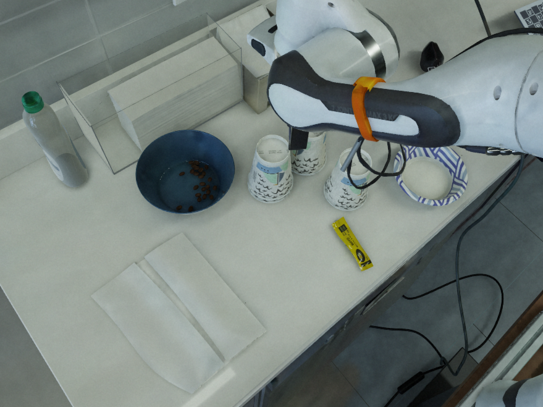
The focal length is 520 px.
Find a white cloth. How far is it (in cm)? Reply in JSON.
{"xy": [161, 328], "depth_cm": 86.0}
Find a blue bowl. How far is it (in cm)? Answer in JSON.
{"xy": [170, 186], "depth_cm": 99.5}
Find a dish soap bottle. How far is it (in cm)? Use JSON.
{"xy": [46, 125], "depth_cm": 83.1}
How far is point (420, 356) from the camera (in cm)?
172.5
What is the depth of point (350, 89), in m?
0.544
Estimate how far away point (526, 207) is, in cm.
206.9
